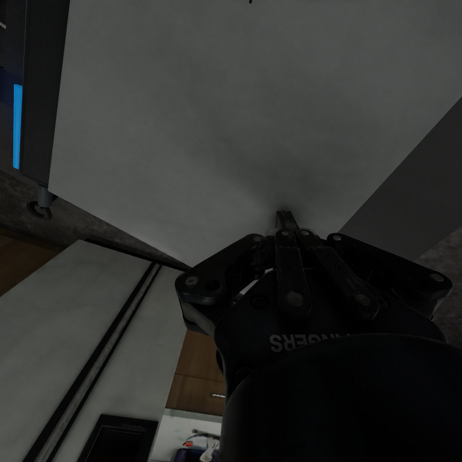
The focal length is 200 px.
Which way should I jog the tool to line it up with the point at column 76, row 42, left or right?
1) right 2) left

2) left

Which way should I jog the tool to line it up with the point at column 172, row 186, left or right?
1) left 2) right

1) left

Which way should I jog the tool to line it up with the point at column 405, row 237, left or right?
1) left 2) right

2) right

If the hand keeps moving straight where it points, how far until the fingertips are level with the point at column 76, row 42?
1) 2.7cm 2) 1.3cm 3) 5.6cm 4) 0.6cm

1) 2.7cm

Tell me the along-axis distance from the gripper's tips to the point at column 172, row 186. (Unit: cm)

1.4cm

